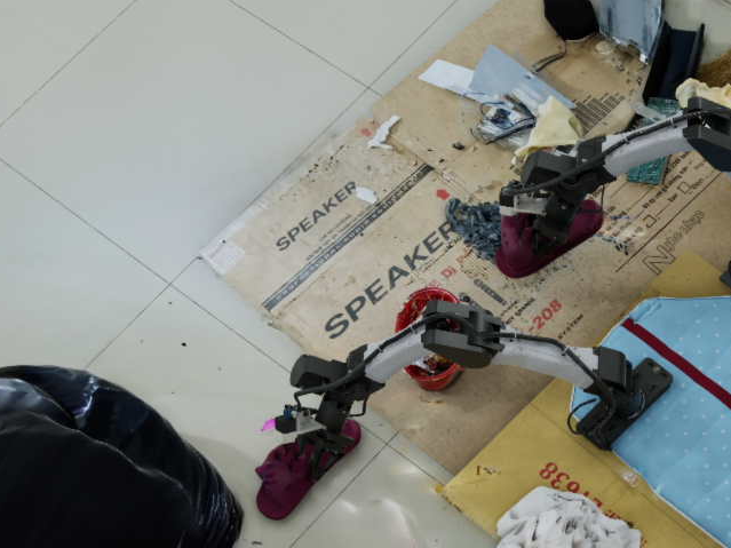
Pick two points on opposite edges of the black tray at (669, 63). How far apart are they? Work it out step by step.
Real span ≈ 9.4 cm
Opposite edges: (653, 58), (696, 71)
Span in pixels = √((696 − 653)² + (71 − 58)²) = 45 px
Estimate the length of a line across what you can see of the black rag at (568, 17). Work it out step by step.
Real span ≈ 10.2 cm
Opposite edges: (548, 21), (595, 14)
Span in pixels = √((595 − 548)² + (21 − 14)²) = 48 px
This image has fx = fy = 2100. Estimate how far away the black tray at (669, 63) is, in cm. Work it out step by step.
Depth = focal length × real span ÷ span in pixels = 2100 × 9.4 ÷ 45 = 438.7 cm
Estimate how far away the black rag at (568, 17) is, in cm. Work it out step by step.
Depth = focal length × real span ÷ span in pixels = 2100 × 10.2 ÷ 48 = 446.2 cm
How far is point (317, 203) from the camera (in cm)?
430.4
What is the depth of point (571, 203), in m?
3.868
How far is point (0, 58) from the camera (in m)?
4.674
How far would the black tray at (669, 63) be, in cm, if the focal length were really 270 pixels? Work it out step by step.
Depth = focal length × real span ÷ span in pixels = 270 × 9.4 ÷ 45 = 56.4 cm
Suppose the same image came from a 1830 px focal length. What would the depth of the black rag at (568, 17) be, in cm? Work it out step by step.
Depth = focal length × real span ÷ span in pixels = 1830 × 10.2 ÷ 48 = 388.9 cm
